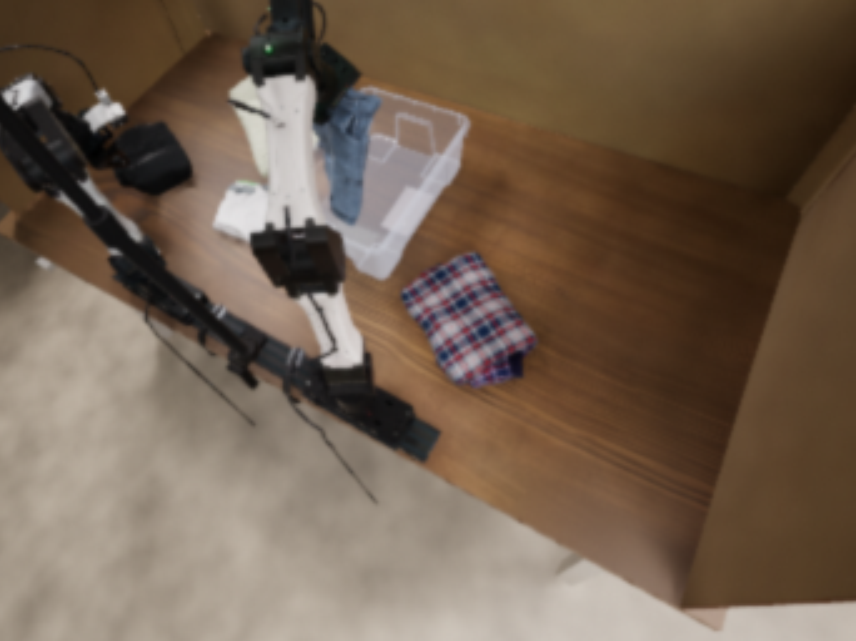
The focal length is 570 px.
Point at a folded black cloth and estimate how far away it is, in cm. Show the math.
Pixel: (143, 153)
Edges: (115, 176), (179, 144)
Span in pixels = sqrt((179 - 115)**2 + (176 - 144)**2) = 72 px
Physical span ~ 17.5 cm
Distance from the camera = focal length * physical span / span in pixels = 570 * 17.5 / 72 = 138.5 cm
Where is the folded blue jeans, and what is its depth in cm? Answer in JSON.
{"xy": [349, 113], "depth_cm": 89.0}
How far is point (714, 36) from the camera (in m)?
0.955
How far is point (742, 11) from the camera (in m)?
0.902
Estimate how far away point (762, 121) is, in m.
1.029
